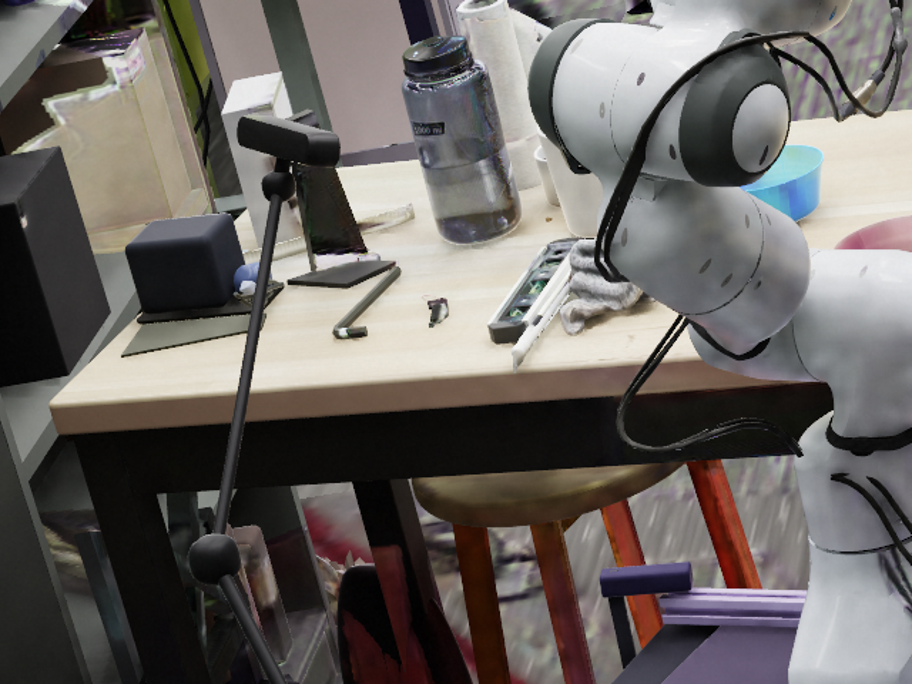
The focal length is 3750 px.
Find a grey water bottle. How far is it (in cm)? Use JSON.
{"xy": [456, 188], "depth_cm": 386.6}
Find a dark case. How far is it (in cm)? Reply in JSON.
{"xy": [195, 275], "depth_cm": 388.8}
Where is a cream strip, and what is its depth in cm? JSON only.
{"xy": [394, 214], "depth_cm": 400.7}
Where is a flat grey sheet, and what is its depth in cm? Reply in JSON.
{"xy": [164, 332], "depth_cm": 387.7}
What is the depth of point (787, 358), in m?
3.088
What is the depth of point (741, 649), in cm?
334.2
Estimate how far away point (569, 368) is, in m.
3.530
